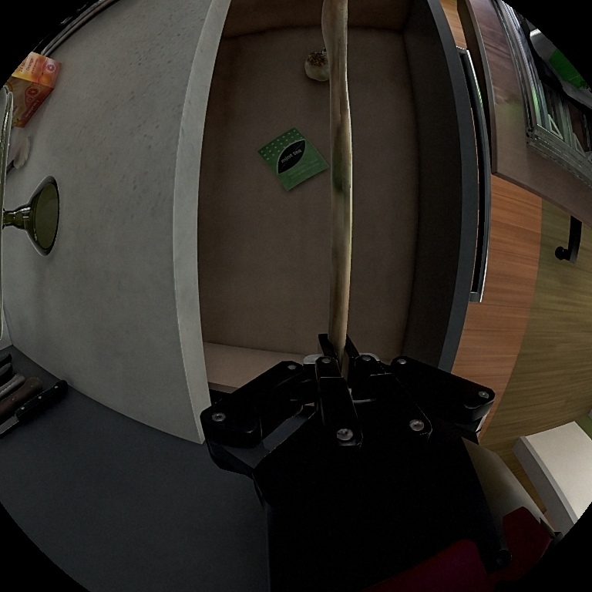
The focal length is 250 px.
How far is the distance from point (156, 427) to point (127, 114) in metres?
0.352

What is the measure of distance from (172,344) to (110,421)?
0.183 metres

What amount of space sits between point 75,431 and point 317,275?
0.410m

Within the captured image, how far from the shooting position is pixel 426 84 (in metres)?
0.211

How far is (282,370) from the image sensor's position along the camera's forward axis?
11.5 cm

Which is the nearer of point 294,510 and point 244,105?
point 294,510

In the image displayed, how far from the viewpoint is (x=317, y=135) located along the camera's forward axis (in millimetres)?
310

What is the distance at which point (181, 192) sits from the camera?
181 mm

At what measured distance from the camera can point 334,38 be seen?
0.090 m

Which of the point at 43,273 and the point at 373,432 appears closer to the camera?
the point at 373,432

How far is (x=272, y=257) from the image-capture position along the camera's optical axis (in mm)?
364

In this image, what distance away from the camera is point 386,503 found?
0.105 feet

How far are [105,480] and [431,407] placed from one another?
29.9cm

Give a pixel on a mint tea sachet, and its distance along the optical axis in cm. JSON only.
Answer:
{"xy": [284, 149], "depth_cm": 32.0}

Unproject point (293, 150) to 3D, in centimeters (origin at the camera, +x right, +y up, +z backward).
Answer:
(-0.4, 21.0, -31.8)

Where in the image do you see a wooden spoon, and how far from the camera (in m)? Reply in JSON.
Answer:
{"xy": [331, 19], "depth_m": 0.084}

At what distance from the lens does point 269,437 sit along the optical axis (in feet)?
0.857

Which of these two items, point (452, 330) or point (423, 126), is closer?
point (452, 330)

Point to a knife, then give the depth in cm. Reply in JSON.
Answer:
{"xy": [44, 402], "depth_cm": 20.3}

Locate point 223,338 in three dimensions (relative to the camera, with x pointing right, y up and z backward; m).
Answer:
(-0.123, -0.072, -0.409)
